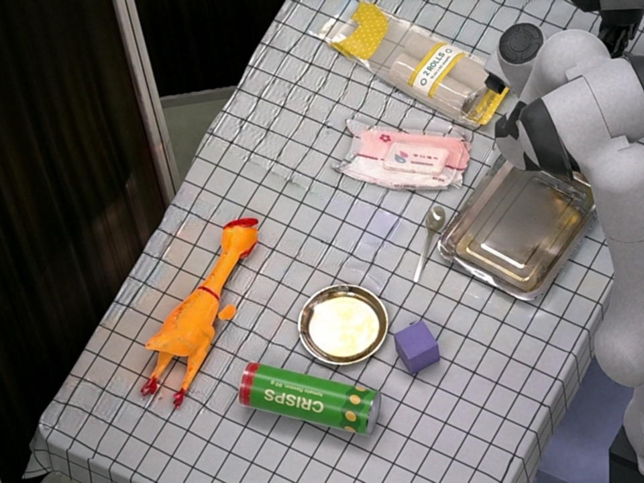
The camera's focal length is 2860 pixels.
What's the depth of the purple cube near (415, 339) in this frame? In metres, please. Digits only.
4.35

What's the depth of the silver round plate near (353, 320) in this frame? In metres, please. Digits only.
4.43

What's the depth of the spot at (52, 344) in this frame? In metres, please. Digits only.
4.78

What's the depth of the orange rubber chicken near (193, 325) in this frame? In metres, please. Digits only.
4.39

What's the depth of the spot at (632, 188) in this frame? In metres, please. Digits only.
3.78

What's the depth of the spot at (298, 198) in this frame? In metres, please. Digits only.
4.56

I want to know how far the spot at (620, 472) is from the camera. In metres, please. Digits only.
4.33

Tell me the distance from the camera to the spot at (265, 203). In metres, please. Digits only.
4.56

